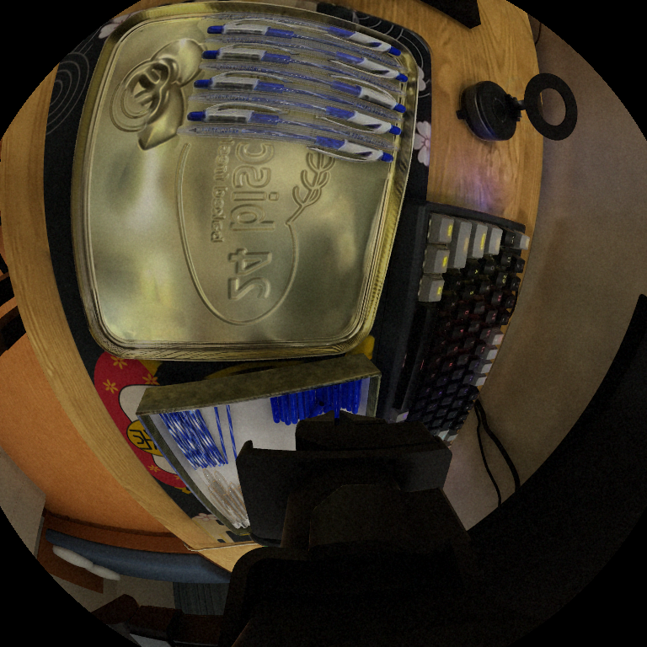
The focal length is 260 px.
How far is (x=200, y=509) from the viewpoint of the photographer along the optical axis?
291 mm

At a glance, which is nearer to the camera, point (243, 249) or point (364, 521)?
point (364, 521)

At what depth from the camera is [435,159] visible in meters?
0.166

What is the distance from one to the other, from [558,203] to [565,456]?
12.28 inches

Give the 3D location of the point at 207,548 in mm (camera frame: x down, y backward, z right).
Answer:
(525, -388, -270)

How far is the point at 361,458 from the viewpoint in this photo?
100 millimetres

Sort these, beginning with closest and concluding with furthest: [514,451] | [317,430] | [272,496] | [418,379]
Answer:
[272,496], [317,430], [418,379], [514,451]

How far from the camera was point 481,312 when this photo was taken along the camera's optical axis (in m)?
0.208

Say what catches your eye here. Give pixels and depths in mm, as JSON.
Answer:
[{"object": "black phone holder", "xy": [497, 112], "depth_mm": 132}]

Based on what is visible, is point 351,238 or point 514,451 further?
point 514,451

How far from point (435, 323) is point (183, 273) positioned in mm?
197

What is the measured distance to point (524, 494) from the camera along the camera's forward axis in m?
0.162

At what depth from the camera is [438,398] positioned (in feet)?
0.857

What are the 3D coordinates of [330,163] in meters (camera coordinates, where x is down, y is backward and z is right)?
(-0.105, -0.146, 0.005)

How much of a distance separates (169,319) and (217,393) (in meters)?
0.066

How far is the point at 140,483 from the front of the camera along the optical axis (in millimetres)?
236

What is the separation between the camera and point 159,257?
0.140 meters

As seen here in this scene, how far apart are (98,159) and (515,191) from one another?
0.376 m
